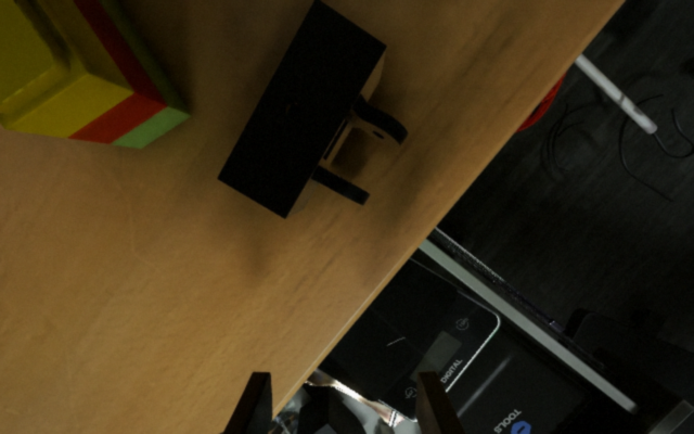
Query: Tell me whether the point at (449, 78) is closer to the camera than the open drawer at (638, 398). Yes or no?
Result: yes
Query: Of the two, the point at (565, 129) and the toy brick at (143, 87), which is closest to the camera?
Result: the toy brick at (143, 87)
Query: So how far is the open drawer at (638, 398) from the toy brick at (143, 87) (inches)?
Result: 18.4 in
Query: Depth-wise, the point at (622, 202) or the point at (35, 42): which comes first?
Result: the point at (35, 42)
